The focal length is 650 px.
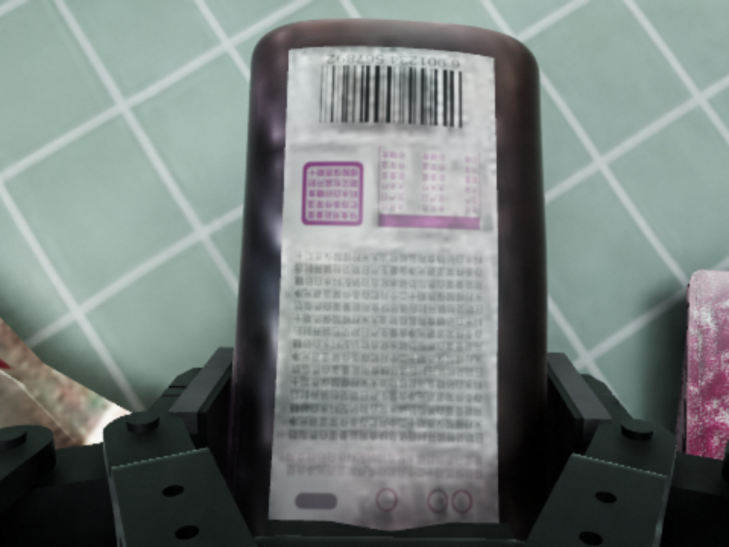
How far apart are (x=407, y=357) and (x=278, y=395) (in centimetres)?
2.5

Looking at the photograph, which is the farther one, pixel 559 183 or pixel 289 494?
pixel 559 183

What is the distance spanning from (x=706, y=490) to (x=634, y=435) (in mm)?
13

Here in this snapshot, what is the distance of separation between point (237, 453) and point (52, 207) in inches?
4.74

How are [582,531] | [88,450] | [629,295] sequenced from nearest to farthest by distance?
[582,531], [88,450], [629,295]

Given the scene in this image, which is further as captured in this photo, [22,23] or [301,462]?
[22,23]

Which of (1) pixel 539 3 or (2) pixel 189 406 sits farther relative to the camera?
(1) pixel 539 3

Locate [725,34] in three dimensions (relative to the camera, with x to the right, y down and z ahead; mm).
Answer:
(116, -77, 205)

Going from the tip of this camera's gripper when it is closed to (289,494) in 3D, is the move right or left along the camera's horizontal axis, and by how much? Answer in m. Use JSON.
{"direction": "left", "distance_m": 0.020}

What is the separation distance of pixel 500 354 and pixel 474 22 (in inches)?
5.09

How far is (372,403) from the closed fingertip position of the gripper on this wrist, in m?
0.030

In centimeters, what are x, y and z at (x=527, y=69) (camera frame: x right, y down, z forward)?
(3.4, -4.2, 13.3)

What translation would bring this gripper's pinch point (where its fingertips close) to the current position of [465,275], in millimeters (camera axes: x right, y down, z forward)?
(13, -27, -27)

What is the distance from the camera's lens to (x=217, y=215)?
0.203m

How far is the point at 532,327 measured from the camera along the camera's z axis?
0.124m

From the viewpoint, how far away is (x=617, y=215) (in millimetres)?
198

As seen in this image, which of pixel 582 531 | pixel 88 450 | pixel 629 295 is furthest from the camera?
pixel 629 295

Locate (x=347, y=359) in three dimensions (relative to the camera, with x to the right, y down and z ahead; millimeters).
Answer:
(-3, 16, 121)

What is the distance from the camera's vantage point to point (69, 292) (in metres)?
0.200

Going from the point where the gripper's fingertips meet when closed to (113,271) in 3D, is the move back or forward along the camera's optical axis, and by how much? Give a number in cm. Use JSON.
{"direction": "forward", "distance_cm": 5.1}

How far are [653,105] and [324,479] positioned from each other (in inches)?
6.22

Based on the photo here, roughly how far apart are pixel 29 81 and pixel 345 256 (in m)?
0.143

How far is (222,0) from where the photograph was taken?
0.692ft

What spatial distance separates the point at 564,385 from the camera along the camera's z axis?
0.125m

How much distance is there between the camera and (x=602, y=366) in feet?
0.633

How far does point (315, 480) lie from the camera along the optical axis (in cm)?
11.8

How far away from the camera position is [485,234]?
12.4 cm
